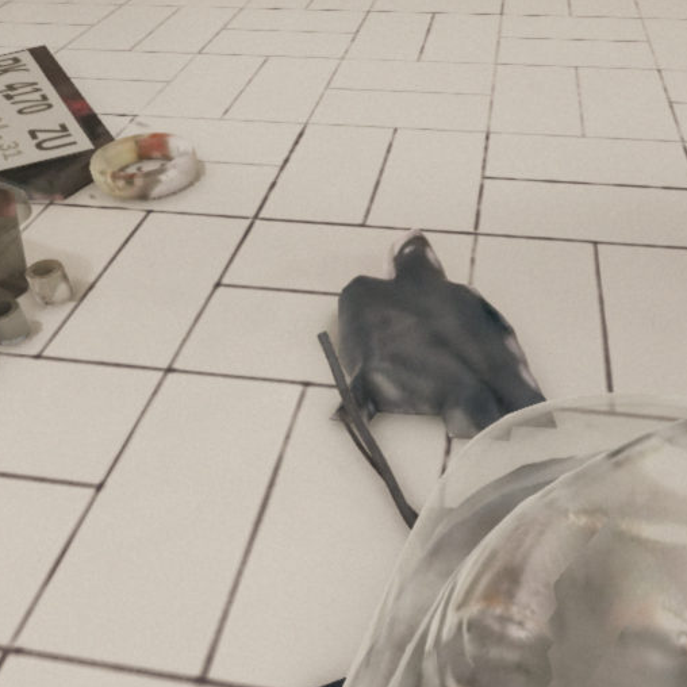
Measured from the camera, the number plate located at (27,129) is 721 millimetres away.
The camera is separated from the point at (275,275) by 539 millimetres.
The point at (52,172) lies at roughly 649 millimetres from the camera.
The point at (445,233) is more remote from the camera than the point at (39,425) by 143 millimetres.
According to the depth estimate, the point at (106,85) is 865 millimetres from the camera.
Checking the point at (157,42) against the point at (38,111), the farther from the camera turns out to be the point at (157,42).
